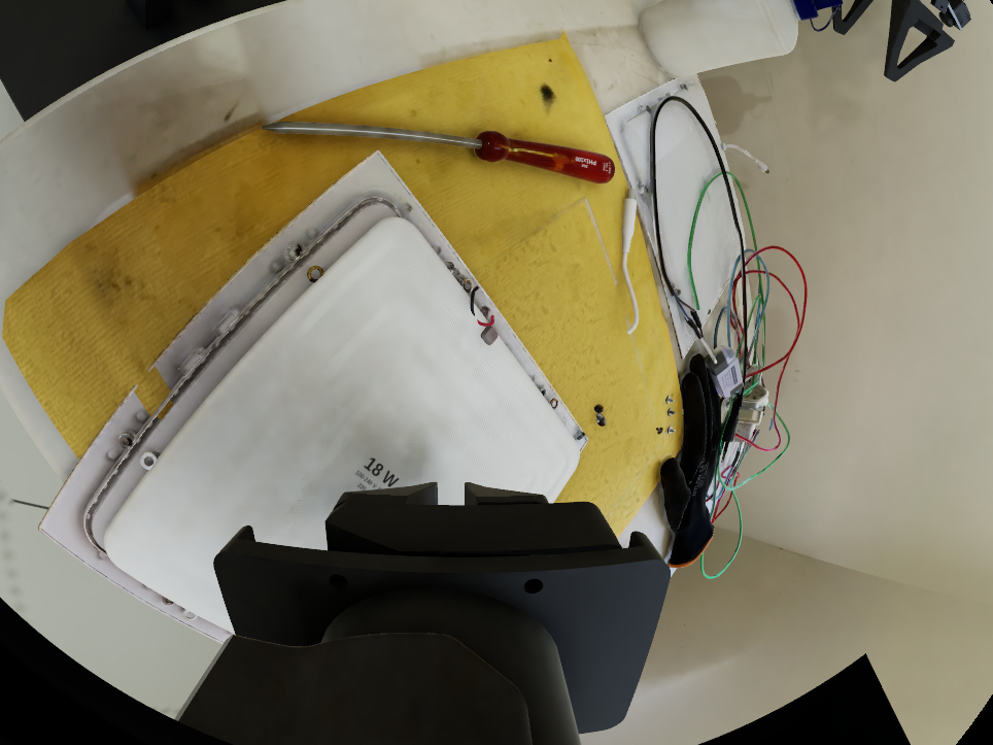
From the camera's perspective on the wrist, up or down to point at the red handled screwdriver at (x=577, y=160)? Up.
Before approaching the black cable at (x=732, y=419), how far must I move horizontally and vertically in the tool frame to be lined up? 288 mm to the right, then 35 mm down.
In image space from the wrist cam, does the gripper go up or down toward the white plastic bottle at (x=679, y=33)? Up.
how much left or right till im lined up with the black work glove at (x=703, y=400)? 228 mm to the right.
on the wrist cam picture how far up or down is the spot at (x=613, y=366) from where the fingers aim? 39 mm up.
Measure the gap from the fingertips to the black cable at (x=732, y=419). 358 mm.
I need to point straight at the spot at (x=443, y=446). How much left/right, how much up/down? 4 mm to the left, then 17 mm up.
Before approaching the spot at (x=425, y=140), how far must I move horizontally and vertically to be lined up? 12 mm to the left, then 158 mm up.
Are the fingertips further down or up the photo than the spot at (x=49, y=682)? Up.
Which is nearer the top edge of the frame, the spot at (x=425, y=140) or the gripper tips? The spot at (x=425, y=140).
